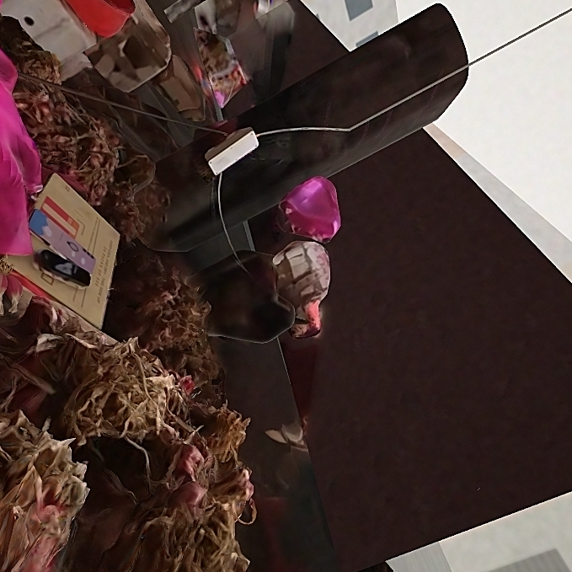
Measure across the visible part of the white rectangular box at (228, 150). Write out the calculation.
Real size: about 18.6 cm
Edge pixels: (208, 165), (254, 133)
Size in the image = sqrt((254 - 208)^2 + (165 - 133)^2) = 56 px
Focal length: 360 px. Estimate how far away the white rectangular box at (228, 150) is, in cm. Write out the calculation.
Depth = focal length * real size / size in the image = 360 * 18.6 / 56 = 119.6 cm
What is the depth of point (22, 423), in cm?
33.0
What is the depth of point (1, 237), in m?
0.671
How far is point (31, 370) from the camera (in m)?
0.384
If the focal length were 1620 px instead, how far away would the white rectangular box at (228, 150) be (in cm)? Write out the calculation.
Depth = focal length * real size / size in the image = 1620 * 18.6 / 56 = 538.1 cm
